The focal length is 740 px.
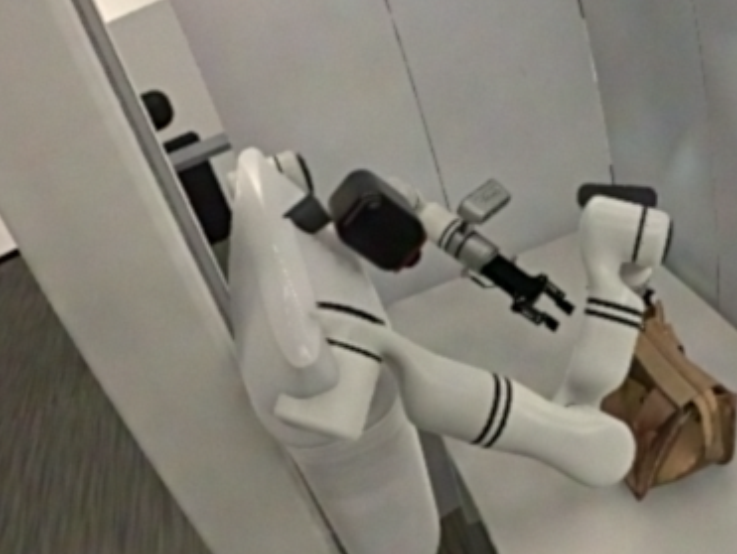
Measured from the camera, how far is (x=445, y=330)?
1542 millimetres

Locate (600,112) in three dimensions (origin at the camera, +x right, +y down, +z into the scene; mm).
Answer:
(532, -379, 1603)

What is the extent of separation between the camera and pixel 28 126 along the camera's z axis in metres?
0.629

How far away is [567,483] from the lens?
1.115 metres

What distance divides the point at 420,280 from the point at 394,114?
0.398 meters

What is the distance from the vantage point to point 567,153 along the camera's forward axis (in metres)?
1.643

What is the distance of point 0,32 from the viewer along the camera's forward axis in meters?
0.583

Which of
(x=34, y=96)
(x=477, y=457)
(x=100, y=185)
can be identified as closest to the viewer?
(x=34, y=96)

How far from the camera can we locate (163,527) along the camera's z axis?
7.547 feet

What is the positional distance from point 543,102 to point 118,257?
3.723 feet

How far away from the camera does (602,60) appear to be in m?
1.493

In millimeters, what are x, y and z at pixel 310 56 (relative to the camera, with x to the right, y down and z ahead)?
(-105, -428, 1383)

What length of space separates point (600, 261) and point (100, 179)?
487mm

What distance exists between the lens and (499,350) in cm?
143.9

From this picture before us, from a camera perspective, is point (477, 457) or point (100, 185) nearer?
point (100, 185)

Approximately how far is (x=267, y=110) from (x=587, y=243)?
2.755 feet

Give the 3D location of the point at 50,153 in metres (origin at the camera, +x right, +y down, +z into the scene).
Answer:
(-0.298, -0.122, 0.646)

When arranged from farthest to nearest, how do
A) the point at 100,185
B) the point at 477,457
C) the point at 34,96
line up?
the point at 477,457, the point at 100,185, the point at 34,96

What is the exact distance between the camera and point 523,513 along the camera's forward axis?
1091 millimetres

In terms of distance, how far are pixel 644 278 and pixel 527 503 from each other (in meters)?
0.486

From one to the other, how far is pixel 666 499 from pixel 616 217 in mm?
564
